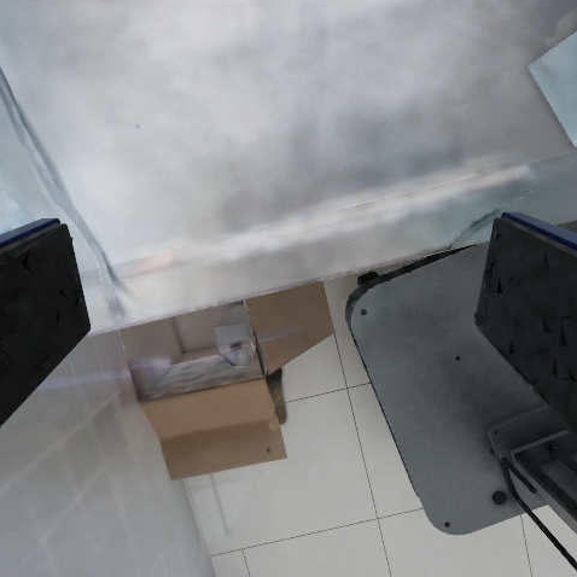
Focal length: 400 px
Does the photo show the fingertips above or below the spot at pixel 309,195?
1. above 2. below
2

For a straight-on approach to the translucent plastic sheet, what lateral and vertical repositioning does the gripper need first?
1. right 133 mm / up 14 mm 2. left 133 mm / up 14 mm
2

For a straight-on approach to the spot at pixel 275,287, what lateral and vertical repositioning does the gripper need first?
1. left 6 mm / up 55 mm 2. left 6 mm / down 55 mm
2

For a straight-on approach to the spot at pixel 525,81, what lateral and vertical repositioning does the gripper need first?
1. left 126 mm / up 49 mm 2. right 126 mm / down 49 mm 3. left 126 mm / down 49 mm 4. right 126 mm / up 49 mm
4

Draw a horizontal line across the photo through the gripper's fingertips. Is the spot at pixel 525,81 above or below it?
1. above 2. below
1

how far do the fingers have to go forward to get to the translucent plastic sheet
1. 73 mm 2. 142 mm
2

